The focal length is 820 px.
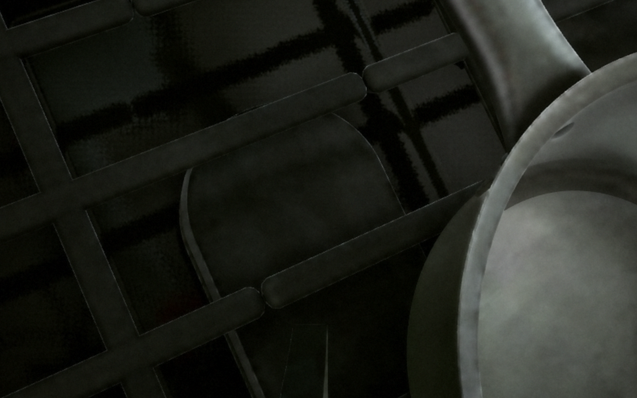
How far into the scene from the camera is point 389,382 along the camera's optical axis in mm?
285

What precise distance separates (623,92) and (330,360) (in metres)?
0.13

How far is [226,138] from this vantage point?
0.26 meters

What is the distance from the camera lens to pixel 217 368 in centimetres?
30.1

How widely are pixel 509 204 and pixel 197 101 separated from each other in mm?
128

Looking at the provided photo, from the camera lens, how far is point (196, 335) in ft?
0.80

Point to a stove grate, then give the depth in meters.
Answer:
(47,165), 0.245 meters

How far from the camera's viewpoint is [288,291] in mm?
253

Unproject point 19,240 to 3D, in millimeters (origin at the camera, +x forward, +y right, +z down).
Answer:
(300, -109, 15)

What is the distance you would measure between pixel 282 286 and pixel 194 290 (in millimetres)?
63

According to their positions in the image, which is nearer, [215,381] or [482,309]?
[482,309]

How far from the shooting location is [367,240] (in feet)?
0.86

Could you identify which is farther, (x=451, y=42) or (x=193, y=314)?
(x=451, y=42)

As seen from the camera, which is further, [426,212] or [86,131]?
[86,131]

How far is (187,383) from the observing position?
29.7cm

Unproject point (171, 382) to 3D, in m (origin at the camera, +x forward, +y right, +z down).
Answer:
(0.296, -0.053, 0.066)

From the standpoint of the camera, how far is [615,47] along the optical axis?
0.33 metres

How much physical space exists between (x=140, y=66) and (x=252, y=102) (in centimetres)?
4.5
